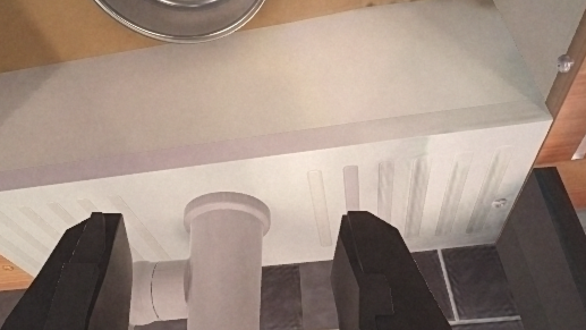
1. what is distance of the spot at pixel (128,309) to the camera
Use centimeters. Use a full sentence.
Relative to the camera, the spot at pixel (128,309) sits at a depth of 10.4 cm.
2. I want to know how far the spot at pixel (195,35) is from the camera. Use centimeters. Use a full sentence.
From where the picture was taken, the spot at pixel (195,35) is about 24.6 cm away.
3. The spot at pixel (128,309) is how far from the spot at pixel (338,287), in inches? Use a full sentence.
The 3D distance between the spot at pixel (338,287) and the spot at pixel (128,309) comes to 1.9 in.
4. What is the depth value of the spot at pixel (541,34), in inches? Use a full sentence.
The distance between the lens and the spot at pixel (541,34) is 8.4 in.
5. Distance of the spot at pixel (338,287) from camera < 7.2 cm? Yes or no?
no
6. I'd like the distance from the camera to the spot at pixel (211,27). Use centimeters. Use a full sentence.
Seen from the camera, the spot at pixel (211,27) lies at a depth of 24.8 cm.
